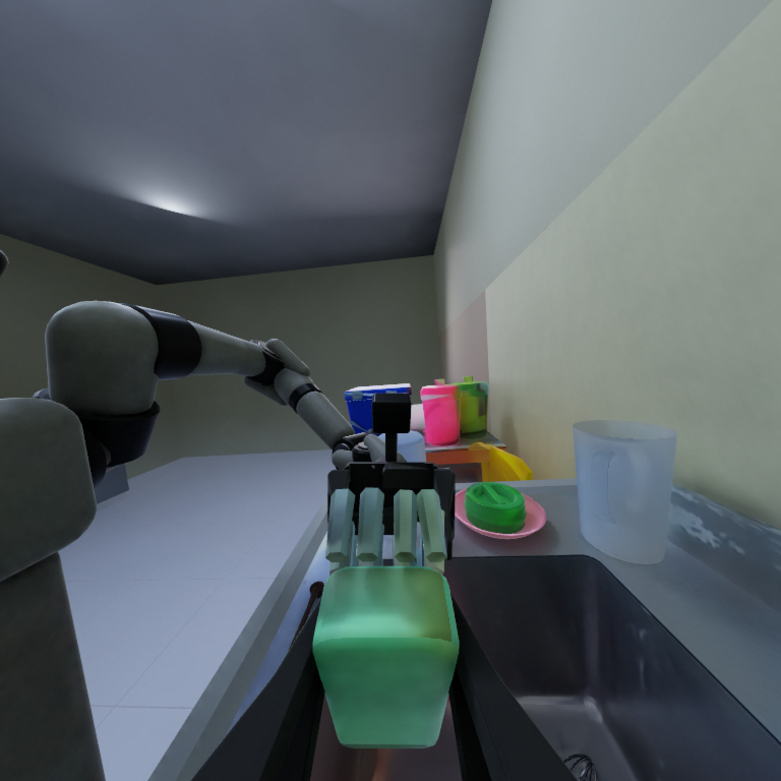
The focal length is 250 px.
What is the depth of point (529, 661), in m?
0.472
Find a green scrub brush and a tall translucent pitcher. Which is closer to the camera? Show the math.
Green scrub brush: pixel (372, 633), depth ≈ 6.7 cm
Tall translucent pitcher: pixel (621, 521), depth ≈ 42.4 cm
Compare the depths: 6.7 < 42.4
Closer to the camera: green scrub brush
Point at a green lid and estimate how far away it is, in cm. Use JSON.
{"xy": [485, 499], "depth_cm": 57.5}
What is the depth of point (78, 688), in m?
0.228
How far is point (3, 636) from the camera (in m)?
0.188
